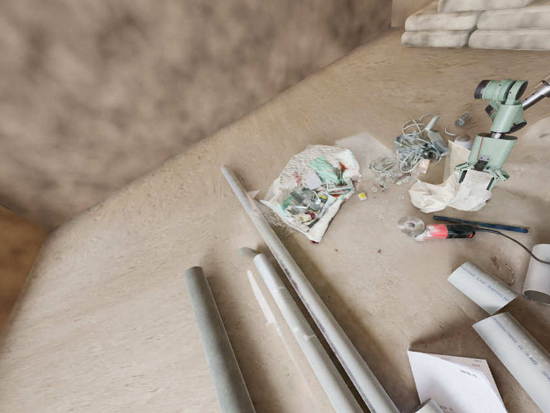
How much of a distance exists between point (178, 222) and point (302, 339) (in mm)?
1317

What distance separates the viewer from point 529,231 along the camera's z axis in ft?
3.091

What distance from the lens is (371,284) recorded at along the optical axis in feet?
3.274

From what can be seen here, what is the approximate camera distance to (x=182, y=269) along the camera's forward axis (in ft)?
4.598

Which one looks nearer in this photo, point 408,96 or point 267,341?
point 267,341

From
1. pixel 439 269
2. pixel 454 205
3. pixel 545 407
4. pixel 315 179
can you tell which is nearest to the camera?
pixel 545 407

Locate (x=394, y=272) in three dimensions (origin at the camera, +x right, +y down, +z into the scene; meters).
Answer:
(0.538, 0.300, 1.000)

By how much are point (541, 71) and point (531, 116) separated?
1.731ft

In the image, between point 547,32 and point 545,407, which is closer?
point 545,407

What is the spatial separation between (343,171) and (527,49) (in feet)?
5.780

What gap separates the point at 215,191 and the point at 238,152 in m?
0.538

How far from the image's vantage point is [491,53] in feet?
6.049

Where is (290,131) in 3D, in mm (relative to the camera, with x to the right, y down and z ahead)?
(140, -717, 2078)

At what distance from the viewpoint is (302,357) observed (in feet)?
2.946

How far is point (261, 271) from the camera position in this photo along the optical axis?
112.8 centimetres

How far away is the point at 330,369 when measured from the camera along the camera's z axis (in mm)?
789

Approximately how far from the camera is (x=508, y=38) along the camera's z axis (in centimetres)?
174.4
